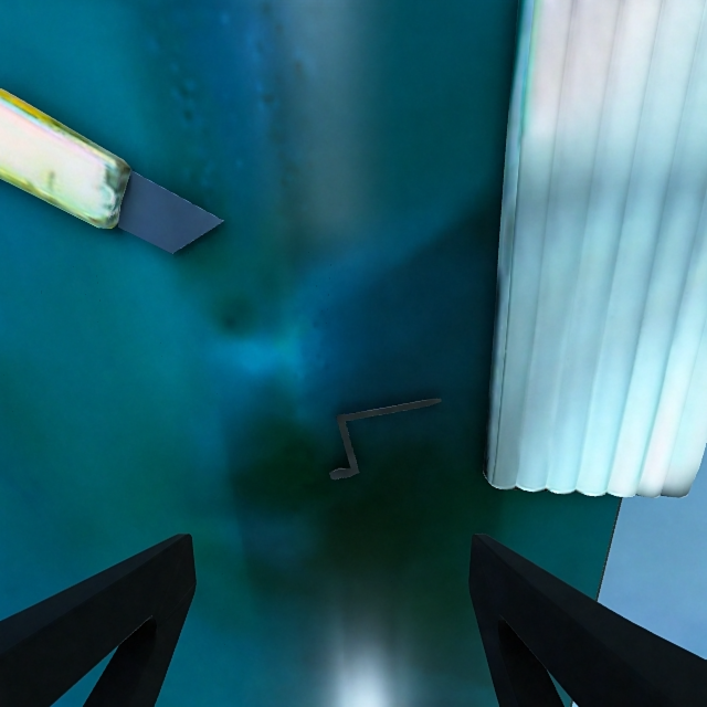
Relative to the fingertips, is the bent metal strip or the yellow utility knife nearer? Answer: the bent metal strip
sideways offset the surface at x=182, y=690 vs gripper
I need it in centimetres. Answer: 9.4 centimeters left
The surface at x=143, y=475: nearer than 23 centimeters to the end effector's fingertips? Reply YES or NO. Answer: YES
Measure the sideways offset of the surface at x=570, y=38 from the jaws. I need it in centimetres. Answer: 6.3 centimeters right
